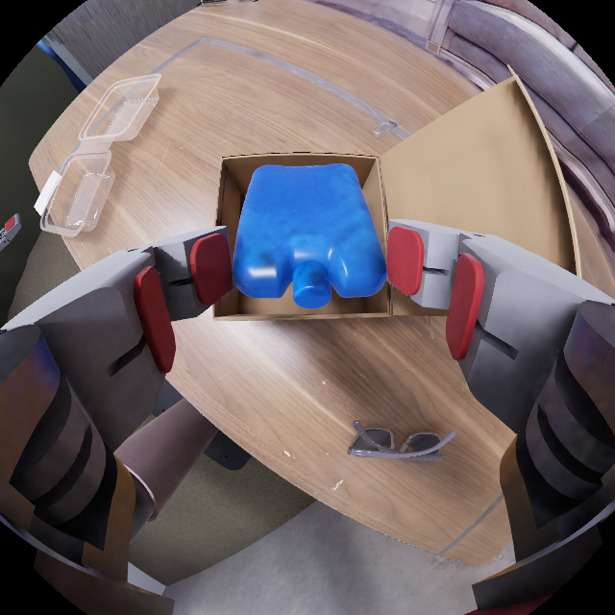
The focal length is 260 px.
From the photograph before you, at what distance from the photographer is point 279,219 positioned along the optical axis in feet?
0.48

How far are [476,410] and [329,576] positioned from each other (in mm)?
930

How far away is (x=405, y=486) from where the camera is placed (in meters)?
0.29

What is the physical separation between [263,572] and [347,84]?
1803 millimetres

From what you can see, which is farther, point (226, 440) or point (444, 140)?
point (226, 440)

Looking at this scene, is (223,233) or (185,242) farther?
(223,233)

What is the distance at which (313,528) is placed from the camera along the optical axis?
0.94 m

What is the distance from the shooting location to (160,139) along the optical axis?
29.6 centimetres

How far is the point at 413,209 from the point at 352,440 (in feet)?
0.88

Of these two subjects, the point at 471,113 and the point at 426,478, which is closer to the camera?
the point at 471,113

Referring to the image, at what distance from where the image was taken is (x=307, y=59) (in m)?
0.30

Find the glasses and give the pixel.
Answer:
(368, 438)

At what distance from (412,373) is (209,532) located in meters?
1.75

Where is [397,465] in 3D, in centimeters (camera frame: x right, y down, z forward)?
(12.2, 21.4, 29.3)

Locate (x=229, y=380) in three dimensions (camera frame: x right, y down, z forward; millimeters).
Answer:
(-93, 86, 292)

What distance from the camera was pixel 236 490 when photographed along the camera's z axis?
114.1 centimetres

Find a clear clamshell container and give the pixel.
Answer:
[82,196]

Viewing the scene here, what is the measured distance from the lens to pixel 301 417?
0.961 ft

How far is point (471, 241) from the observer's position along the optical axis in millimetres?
70
